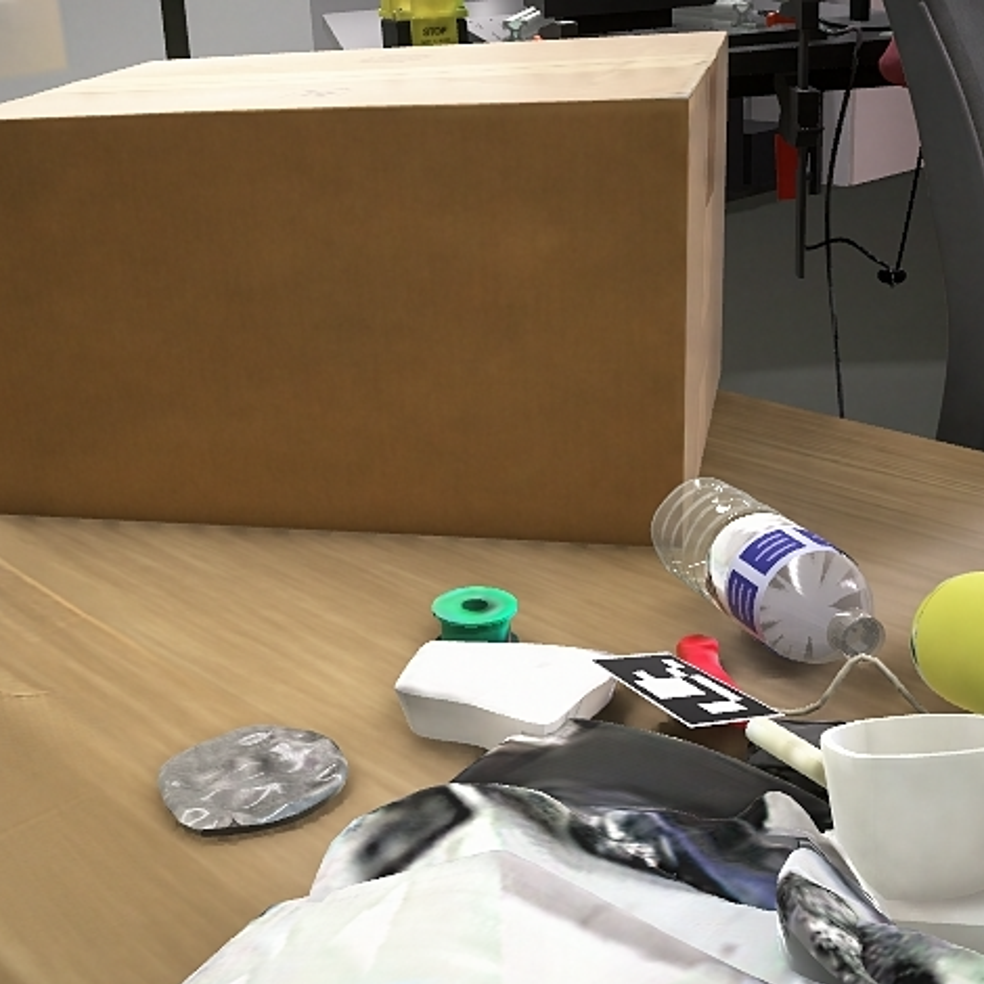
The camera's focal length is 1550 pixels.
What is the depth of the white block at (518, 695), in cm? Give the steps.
True span ≈ 10.5 cm
Edge pixels: (396, 692), (611, 699)
Span in pixels = √((611 − 396)² + (699 − 692)²) = 215 px
Depth = focal length × true span ÷ span in pixels = 1550 × 10.5 ÷ 215 = 75.7 cm
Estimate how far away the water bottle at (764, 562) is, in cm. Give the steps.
True span ≈ 5.7 cm
Edge pixels: (724, 615), (795, 524)
Span in pixels = √((795 − 724)² + (615 − 524)²) = 115 px
Depth = focal length × true span ÷ span in pixels = 1550 × 5.7 ÷ 115 = 76.8 cm
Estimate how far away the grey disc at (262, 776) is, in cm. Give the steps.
True span ≈ 8.5 cm
Edge pixels: (167, 808), (341, 750)
Span in pixels = √((341 − 167)² + (808 − 750)²) = 183 px
Depth = focal length × true span ÷ span in pixels = 1550 × 8.5 ÷ 183 = 72.0 cm
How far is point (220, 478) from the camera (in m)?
0.99
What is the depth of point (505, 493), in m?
0.93
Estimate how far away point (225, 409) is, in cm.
96.8
